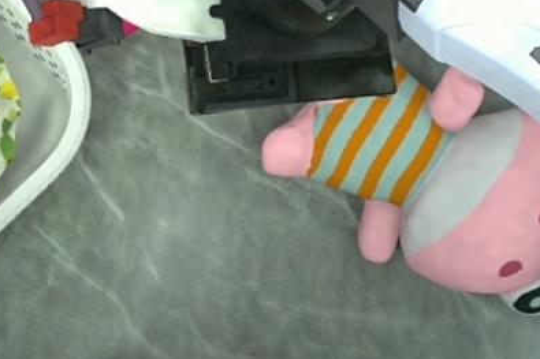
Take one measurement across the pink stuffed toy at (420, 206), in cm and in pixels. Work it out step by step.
Physical span ≈ 11.0 cm
Edge pixels: (381, 263), (485, 114)
Span in pixels = √((485 − 381)² + (263 − 114)²) = 182 px
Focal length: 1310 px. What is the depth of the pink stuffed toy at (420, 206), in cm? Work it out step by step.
Depth = focal length × physical span / span in pixels = 1310 × 11.0 / 182 = 79.2 cm
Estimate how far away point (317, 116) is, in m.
0.79
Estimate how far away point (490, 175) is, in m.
0.75
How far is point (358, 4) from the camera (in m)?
0.47
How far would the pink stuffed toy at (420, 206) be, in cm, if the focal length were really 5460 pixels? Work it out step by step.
Depth = focal length × physical span / span in pixels = 5460 × 11.0 / 182 = 330.0 cm
